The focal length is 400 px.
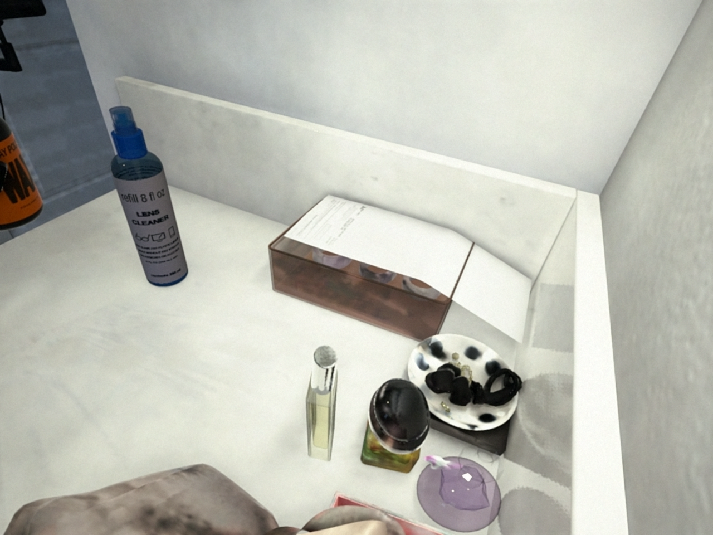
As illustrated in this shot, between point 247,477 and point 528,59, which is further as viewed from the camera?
point 528,59

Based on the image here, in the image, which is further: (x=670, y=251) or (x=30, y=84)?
(x=30, y=84)

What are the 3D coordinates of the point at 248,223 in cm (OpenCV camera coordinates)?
(-16.0, -6.4, 58.5)

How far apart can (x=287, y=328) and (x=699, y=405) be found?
35.3 centimetres

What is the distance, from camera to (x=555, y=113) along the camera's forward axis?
0.384 meters

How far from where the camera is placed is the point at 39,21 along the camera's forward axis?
1.498m

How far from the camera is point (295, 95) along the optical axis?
1.602 feet

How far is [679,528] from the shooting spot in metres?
0.139

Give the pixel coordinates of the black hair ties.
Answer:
(445, 375)

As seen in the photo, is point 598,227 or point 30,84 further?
point 30,84

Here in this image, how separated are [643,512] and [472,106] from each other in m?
0.365

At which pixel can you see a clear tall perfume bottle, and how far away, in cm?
(320, 418), 28.8 cm

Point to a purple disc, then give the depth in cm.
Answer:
[442,496], 28.2 cm

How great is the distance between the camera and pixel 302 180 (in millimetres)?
530

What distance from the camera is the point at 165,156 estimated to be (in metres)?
0.615

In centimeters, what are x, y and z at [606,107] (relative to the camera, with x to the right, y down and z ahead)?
(23.0, -14.7, 36.4)

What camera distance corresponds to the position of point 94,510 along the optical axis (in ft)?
0.526

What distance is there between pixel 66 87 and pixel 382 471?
203.9 cm

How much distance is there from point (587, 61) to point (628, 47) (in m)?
0.030

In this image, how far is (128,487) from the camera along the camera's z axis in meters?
0.184
